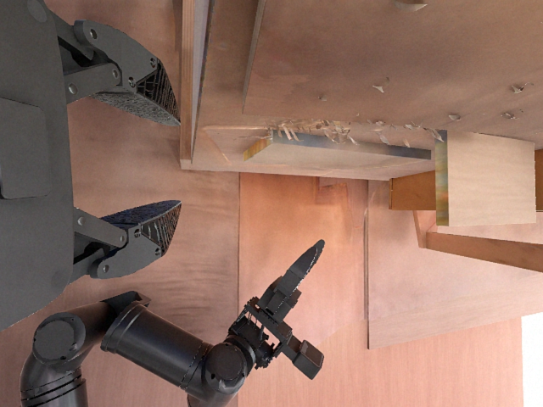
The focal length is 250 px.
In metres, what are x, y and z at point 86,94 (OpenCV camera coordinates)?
(-0.068, -0.040, 0.091)

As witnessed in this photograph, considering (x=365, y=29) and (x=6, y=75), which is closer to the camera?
(x=6, y=75)

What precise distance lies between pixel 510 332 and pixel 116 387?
1.410 meters

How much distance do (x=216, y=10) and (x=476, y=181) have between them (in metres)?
0.333

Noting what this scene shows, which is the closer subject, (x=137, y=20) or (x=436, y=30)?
(x=436, y=30)

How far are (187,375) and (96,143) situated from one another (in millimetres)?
501

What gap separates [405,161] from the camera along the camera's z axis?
0.400m

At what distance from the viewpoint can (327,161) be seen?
15.92 inches

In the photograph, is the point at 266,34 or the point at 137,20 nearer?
the point at 266,34

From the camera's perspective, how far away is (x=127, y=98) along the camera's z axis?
12.6cm

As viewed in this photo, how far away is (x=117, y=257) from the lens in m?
0.111

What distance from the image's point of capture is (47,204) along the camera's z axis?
0.209 feet

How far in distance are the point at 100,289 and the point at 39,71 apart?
62.0 cm

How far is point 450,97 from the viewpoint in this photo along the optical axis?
0.578 feet

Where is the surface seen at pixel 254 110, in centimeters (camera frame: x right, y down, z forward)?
(-1.4, -7.3, 19.7)

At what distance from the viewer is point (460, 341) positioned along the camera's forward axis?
0.919 m

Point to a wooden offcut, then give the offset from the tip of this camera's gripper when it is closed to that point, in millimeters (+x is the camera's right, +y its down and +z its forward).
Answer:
(475,171), offset (319, -7, 104)

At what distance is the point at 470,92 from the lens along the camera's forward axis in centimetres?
16.9
